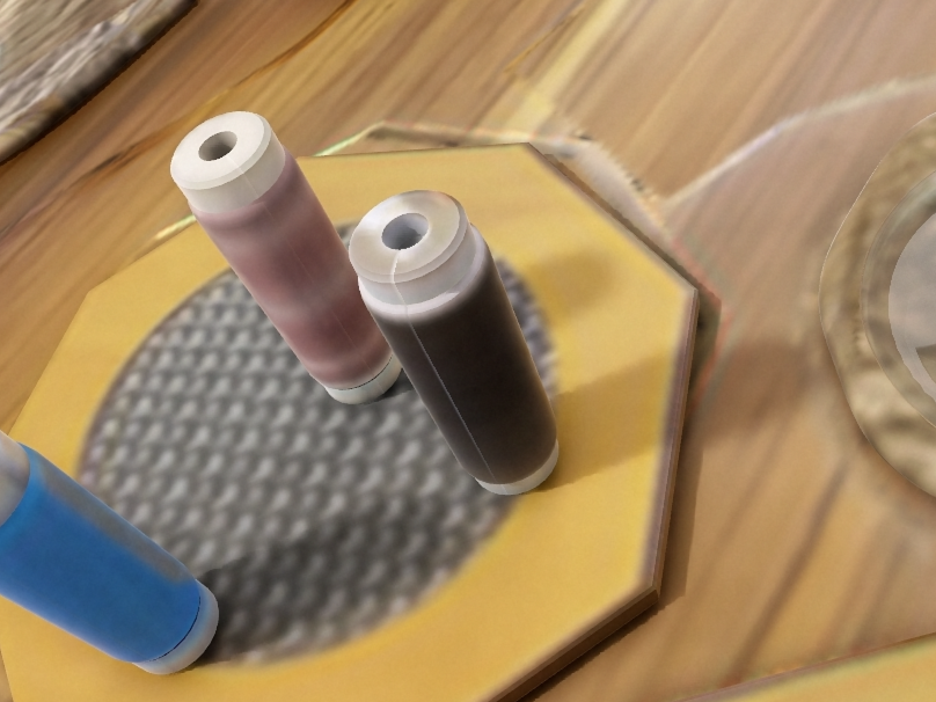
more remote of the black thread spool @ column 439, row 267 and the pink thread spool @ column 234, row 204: the pink thread spool
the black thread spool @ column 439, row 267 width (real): 0.017 m
